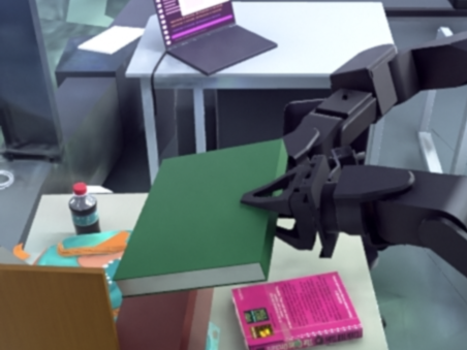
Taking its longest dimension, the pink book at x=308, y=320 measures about 24.2 cm.
